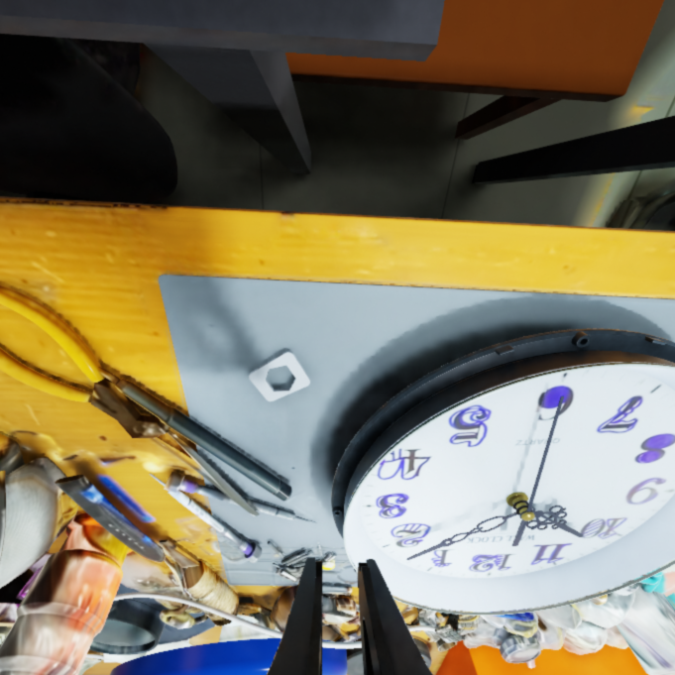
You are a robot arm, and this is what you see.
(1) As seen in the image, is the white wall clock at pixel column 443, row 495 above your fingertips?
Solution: yes
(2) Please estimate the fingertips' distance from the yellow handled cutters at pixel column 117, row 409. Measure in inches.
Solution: 6.0
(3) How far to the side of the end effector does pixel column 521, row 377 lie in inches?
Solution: right 3.1
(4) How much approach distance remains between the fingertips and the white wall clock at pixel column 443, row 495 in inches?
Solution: 2.0
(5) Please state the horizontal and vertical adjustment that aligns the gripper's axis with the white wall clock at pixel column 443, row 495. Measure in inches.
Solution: right 2.3; down 0.7
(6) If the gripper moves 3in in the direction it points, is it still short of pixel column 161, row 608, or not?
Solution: yes
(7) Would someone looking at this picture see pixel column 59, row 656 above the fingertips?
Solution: no
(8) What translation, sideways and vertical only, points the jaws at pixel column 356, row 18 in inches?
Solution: right 0.2; up 6.9
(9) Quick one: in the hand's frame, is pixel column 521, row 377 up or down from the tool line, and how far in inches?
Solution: up 2.1
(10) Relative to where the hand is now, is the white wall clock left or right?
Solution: right
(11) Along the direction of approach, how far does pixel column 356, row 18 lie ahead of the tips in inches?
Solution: 1.5
